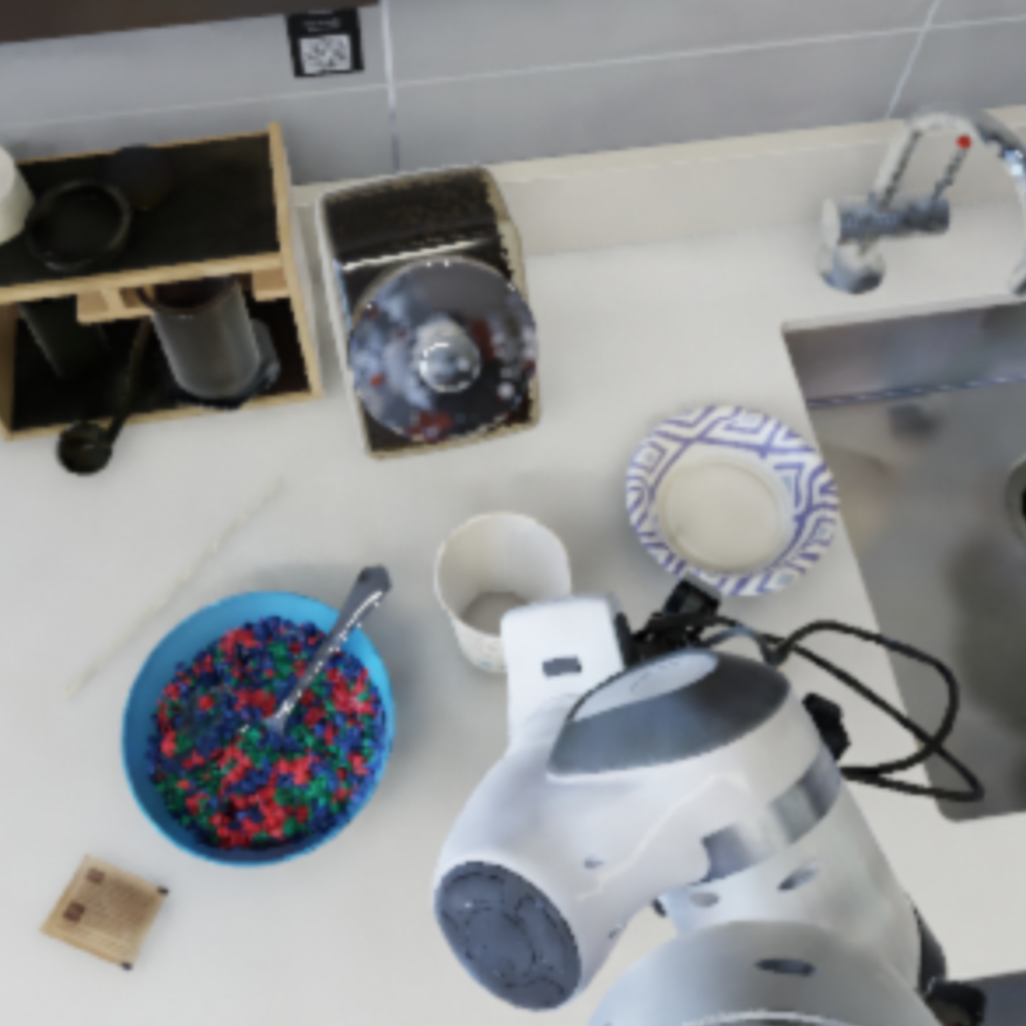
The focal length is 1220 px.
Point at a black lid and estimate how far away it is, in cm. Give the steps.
Location: (99, 225)
Edges: (25, 225), (129, 225)
Size in the image = 129 - 25 = 104 px
Real size: about 7.2 cm
Distance from the camera = focal length * real size / size in the image = 1220 * 7.2 / 104 = 84.5 cm
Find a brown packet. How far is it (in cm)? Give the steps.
Location: (96, 912)
Edges: (63, 892), (149, 931)
Size in the image = sqrt((149 - 63)^2 + (931 - 892)^2) = 94 px
Real size: about 6.3 cm
Distance from the camera = focal length * real size / size in the image = 1220 * 6.3 / 94 = 81.8 cm
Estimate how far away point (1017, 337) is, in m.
1.099
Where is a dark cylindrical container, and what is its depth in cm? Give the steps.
Location: (208, 341)
Edges: (157, 357), (265, 324)
Size in the image = sqrt((265 - 157)^2 + (357 - 324)^2) = 113 px
Real size: about 8.8 cm
Distance from the camera = focal length * real size / size in the image = 1220 * 8.8 / 113 = 95.0 cm
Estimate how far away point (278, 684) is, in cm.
82.2
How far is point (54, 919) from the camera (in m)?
0.776
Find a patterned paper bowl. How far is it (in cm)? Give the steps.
Location: (719, 495)
Edges: (658, 427), (805, 573)
Size in the image = sqrt((805 - 658)^2 + (573 - 427)^2) = 207 px
Real size: about 14.9 cm
Distance from the camera = focal length * real size / size in the image = 1220 * 14.9 / 207 = 87.8 cm
